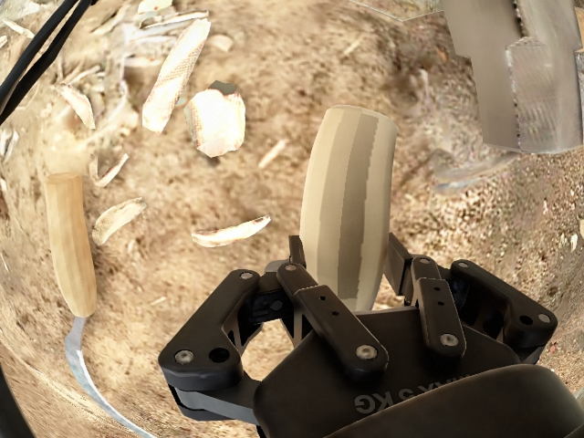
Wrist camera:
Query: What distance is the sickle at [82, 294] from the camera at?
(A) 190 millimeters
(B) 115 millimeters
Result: (A)
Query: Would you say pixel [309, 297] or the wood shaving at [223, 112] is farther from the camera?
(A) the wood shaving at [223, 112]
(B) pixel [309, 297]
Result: (A)
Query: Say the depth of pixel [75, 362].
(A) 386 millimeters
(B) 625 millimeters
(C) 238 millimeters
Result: (C)
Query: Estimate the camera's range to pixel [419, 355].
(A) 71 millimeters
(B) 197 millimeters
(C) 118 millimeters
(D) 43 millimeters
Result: (A)
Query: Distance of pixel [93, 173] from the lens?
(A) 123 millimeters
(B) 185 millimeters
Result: (B)
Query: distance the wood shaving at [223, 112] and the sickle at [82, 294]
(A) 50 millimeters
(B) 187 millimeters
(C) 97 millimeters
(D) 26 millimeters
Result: (B)
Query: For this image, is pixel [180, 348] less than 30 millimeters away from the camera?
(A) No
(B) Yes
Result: (A)
